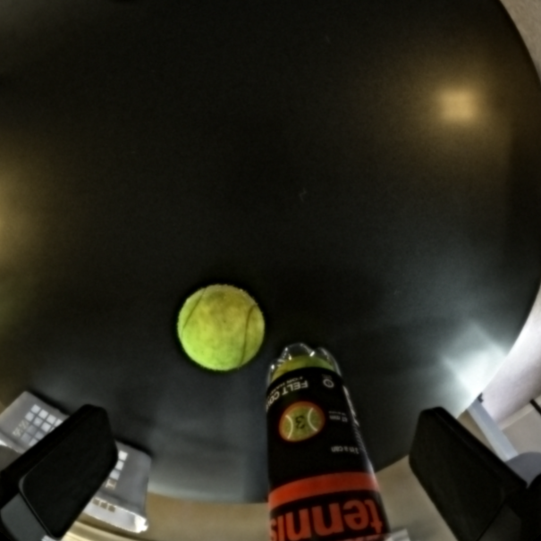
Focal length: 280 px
Operator: How far is the tennis ball can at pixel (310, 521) beyond where the jaws currently end, along the gripper axis in cm? Answer in a sentence.
Robot: Along where the gripper points, the separation between its tips and the tennis ball can is 2.3 cm.
Operator: Give the end-effector-frame move to the spot at pixel (85, 149), all three parts. Give it in cm. Answer in a sentence.
Robot: The hand-frame displacement from the fingertips to the spot at pixel (85, 149) is 16.1 cm left, 13.6 cm up and 12.5 cm forward.
Operator: Follow the gripper's pointing line: does it get within 4.9 cm of the green ball @ (230, 342)? (Y/N)
Robot: Y
Operator: Should the hand be moved left or right to match up with the spot at pixel (445, 376)? Answer in a sentence.
Robot: Horizontally, the spot at pixel (445, 376) is offset from the gripper to the right.
Operator: Which direction, left or right, aligns the end effector with the tennis ball can? Answer in a sentence.
Robot: The side of the gripper that the tennis ball can is on is the right.
Operator: Give the along-axis distance from the fingertip plane to the green ball @ (230, 342). Give it in cm. Answer in a sentence.
Robot: The approach-axis offset between the TCP and the green ball @ (230, 342) is 11.0 cm.
